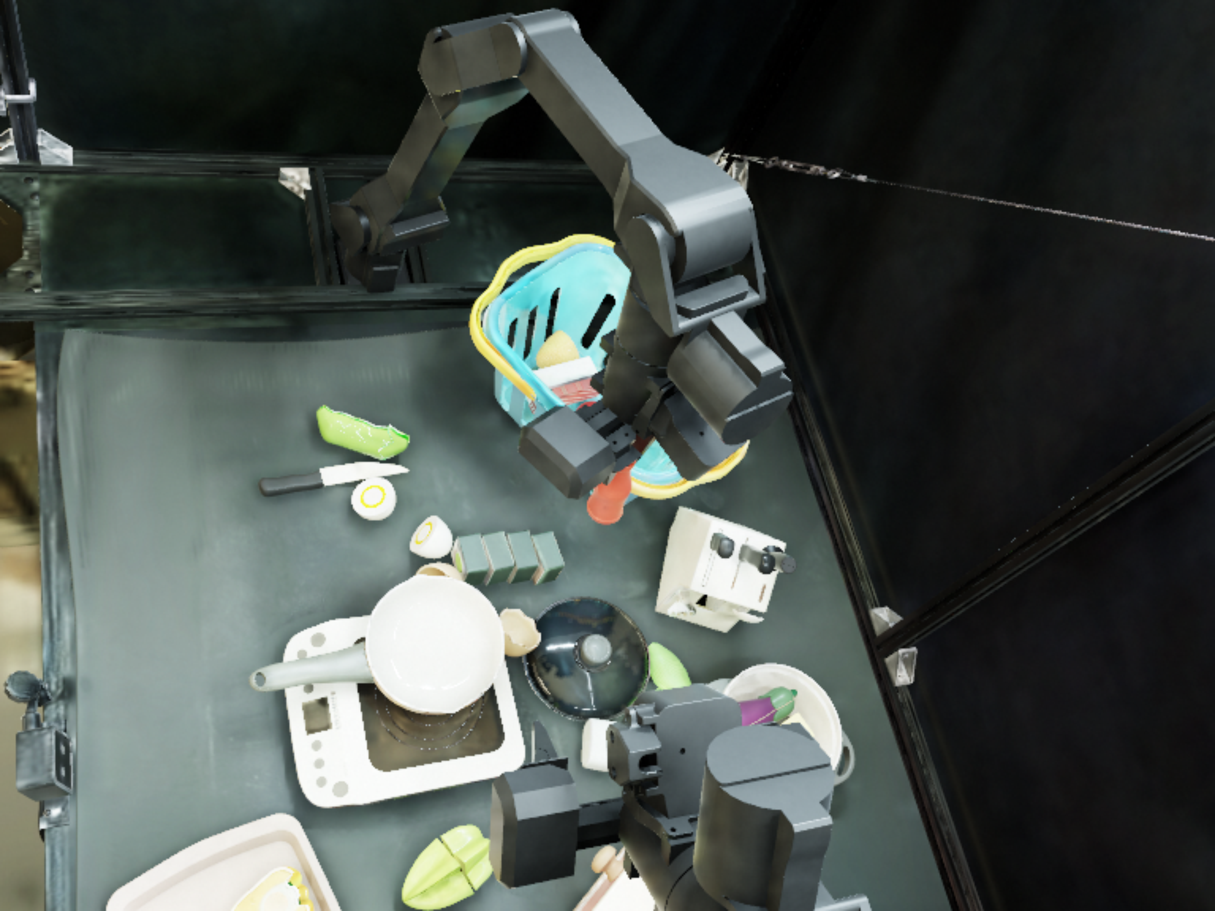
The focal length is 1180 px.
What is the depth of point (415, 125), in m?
0.962
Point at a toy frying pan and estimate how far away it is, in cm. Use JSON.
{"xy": [434, 663], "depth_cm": 99.5}
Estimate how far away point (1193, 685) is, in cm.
82.6
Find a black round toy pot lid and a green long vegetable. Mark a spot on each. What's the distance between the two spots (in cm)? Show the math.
Black round toy pot lid: at (606, 647), depth ≈ 105.4 cm
Green long vegetable: at (348, 432), depth ≈ 108.2 cm
Gap across the image ≈ 30.4 cm
Depth gap = 108.2 − 105.4 = 2.8 cm
Distance = √(gap across the image² + depth gap²) = √(30.4² + 2.8²) = 30.5 cm
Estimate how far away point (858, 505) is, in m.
1.216
